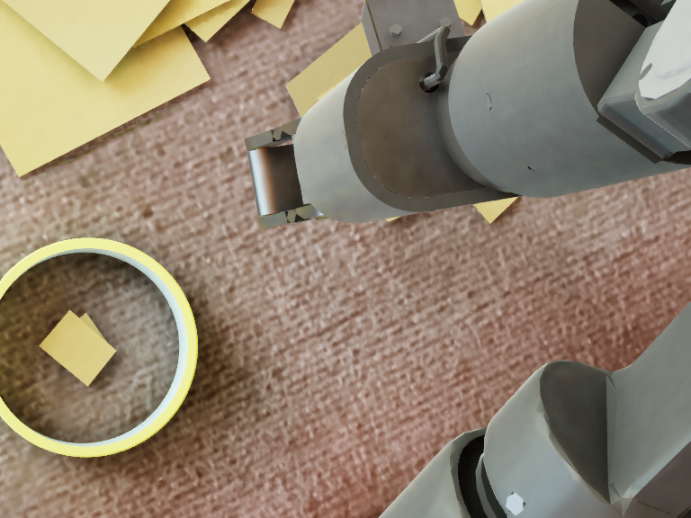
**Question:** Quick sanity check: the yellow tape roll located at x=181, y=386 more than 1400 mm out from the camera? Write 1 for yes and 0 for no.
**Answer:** 0

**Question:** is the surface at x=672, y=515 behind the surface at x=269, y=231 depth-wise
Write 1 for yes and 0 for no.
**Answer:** 0

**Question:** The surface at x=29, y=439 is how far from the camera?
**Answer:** around 593 mm

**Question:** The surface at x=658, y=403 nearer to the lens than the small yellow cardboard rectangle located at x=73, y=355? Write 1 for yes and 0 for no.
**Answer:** 1

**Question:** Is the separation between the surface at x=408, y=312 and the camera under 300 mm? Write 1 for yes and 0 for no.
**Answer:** 0

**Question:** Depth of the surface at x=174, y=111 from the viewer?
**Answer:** around 639 mm

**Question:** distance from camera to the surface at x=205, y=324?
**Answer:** around 637 mm

